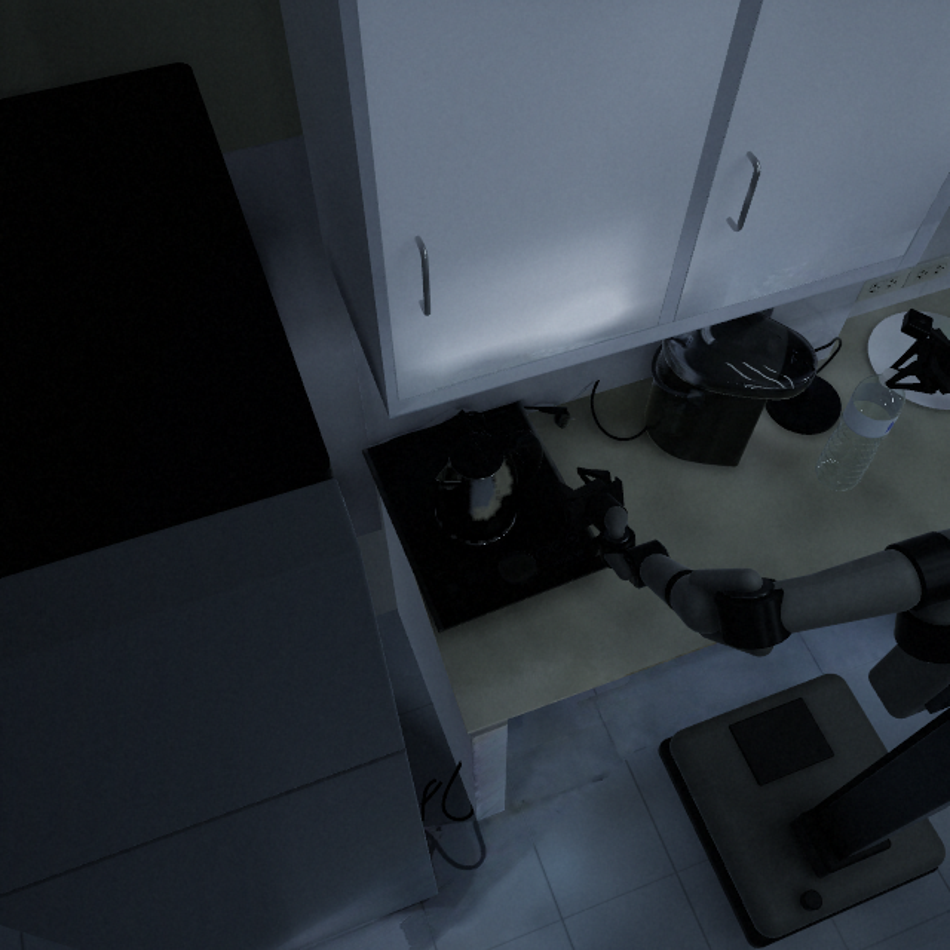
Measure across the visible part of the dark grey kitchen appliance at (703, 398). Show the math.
Real size ≈ 34.3 cm
Edge pixels: (659, 448), (774, 320)
Size in pixels = √((774 - 659)² + (448 - 320)²) = 172 px
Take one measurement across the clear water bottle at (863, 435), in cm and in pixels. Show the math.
Real size ≈ 8.4 cm
Edge pixels: (840, 422), (878, 445)
Size in pixels = √((878 - 840)² + (445 - 422)²) = 44 px
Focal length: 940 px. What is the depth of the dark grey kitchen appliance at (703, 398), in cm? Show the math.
Depth = focal length · real size / size in pixels = 940 · 34.3 / 172 = 187.5 cm
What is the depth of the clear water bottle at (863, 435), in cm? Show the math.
Depth = focal length · real size / size in pixels = 940 · 8.4 / 44 = 179.5 cm
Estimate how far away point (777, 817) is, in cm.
211.6
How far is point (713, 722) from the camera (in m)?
2.238
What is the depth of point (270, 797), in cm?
119.0
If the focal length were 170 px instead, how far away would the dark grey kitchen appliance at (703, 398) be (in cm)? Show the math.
Depth = focal length · real size / size in pixels = 170 · 34.3 / 172 = 33.9 cm
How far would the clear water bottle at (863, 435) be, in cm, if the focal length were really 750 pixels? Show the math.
Depth = focal length · real size / size in pixels = 750 · 8.4 / 44 = 143.2 cm
